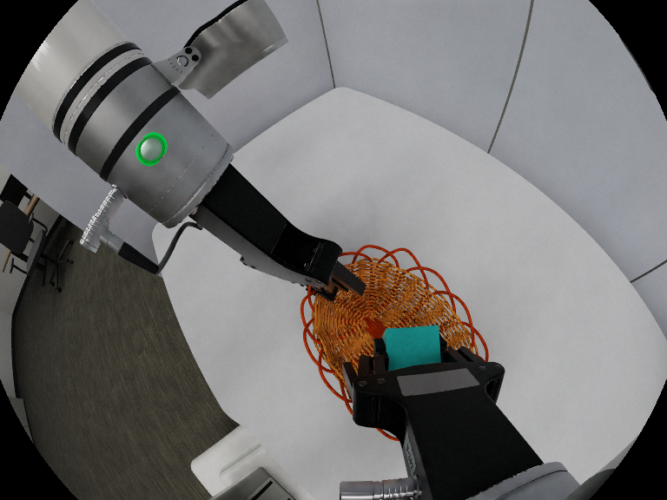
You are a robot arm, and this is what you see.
From where the picture was taken, the orange basket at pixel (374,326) is about 9in away.
From the hand's current position, the orange basket is to the left.
